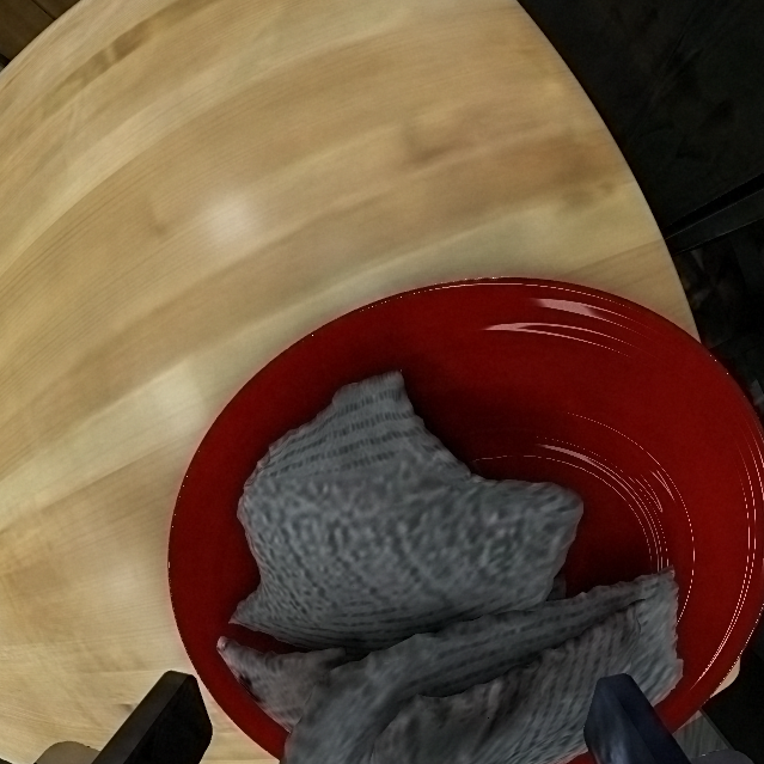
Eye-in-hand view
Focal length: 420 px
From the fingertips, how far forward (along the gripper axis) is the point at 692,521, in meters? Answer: 0.060 m
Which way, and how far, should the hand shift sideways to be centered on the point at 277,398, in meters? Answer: 0.038 m left
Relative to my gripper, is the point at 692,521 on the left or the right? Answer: right
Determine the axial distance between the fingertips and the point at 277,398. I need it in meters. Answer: 0.051 m
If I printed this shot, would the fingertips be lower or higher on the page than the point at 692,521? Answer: lower
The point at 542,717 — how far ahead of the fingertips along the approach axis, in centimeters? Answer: 1.4 cm
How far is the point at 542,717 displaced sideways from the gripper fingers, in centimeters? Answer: 4.3 cm right
